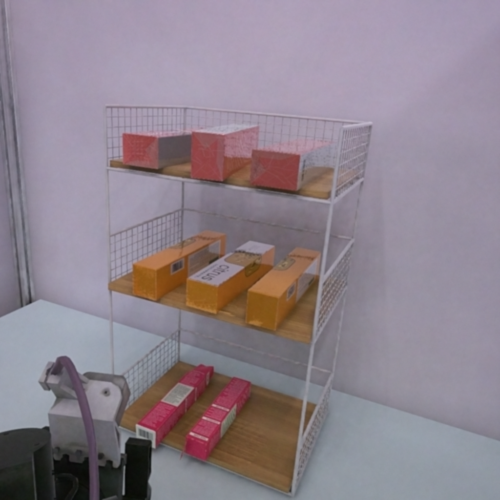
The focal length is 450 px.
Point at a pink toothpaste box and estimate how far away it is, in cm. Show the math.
Position in the image: (230, 404)
Edge pixels: (204, 413), (227, 429)
Size in the image = sqrt((227 - 204)^2 + (429 - 413)^2) = 28 px
Real size ≈ 4.5 cm
Distance from the camera = focal length * real size / size in the image = 450 * 4.5 / 28 = 72.3 cm
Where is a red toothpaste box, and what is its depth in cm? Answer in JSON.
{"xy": [277, 168], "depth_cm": 46.8}
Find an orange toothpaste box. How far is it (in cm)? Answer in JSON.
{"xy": [267, 307], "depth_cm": 52.1}
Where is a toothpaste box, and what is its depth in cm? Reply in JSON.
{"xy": [219, 142], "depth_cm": 47.9}
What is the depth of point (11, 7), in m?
0.905
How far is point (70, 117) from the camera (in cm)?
91.9
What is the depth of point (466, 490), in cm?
63.6
